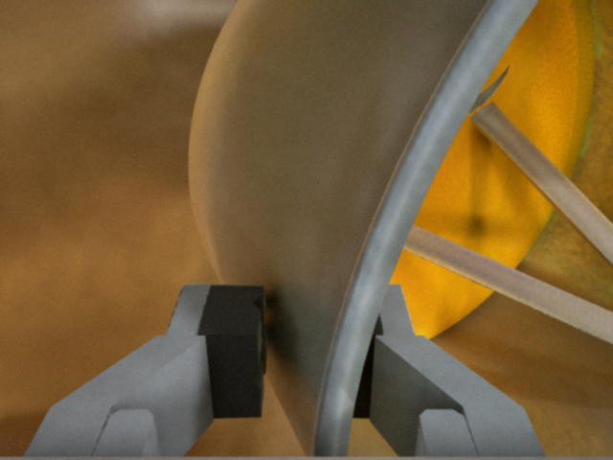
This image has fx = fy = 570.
1. Tell me the distance between the steel ladle seen at (491, 278) and the point at (444, 103). In cm, please. Number only.
12.9
2. Let me know the depth of the point at (578, 38). In cm, please. Number only.
20.1
3. What is the depth value of the steel ladle seen at (491, 278) (cm)? Number only.
17.8
4. Is distance camera to the point at (444, 103) smaller than 12 centimetres? Reply YES or NO.
YES
5. Is the point at (529, 289) nearer the camera than the point at (328, 454), or is it the reverse?
point at (328, 454)
